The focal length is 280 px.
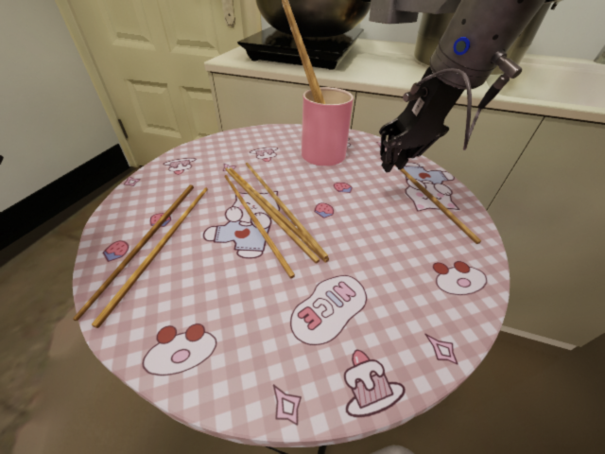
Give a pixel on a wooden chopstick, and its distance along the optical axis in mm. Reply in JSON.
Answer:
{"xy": [233, 186], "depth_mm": 455}

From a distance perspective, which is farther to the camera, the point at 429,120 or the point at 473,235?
the point at 473,235

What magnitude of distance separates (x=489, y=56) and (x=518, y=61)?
65.5 cm

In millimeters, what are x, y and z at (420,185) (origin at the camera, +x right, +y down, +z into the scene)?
(195, -68, 468)

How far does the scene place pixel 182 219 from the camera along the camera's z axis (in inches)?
15.66

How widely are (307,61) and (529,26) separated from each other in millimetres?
570

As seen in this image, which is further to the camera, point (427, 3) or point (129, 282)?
point (129, 282)

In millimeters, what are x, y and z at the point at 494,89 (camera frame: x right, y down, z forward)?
(170, -121, 249)

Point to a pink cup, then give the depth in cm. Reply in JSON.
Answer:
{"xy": [334, 113], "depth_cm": 45.1}

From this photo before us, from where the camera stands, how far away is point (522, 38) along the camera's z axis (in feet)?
2.144

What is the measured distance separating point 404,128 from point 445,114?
4.9 cm

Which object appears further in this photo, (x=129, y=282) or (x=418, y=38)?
(x=418, y=38)

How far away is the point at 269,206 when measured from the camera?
1.377 ft

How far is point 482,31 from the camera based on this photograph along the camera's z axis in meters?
0.228

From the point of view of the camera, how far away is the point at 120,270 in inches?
13.09

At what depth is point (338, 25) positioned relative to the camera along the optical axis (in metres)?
0.736

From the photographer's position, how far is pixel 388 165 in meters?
0.397

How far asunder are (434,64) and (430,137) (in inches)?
4.08

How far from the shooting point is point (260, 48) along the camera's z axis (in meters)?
0.724
